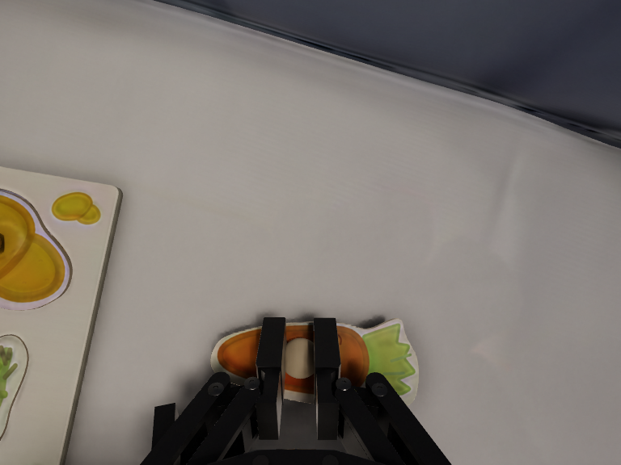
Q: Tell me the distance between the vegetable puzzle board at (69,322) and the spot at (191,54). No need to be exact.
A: 5 inches.
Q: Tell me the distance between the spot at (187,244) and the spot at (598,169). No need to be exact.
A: 7 inches.
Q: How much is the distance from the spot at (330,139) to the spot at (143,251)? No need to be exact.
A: 4 inches.
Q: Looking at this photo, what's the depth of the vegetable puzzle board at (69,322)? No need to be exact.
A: 7 inches.
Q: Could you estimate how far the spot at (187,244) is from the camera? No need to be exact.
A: 7 inches.
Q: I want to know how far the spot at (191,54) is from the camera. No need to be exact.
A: 7 inches.
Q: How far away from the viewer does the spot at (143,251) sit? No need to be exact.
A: 7 inches.
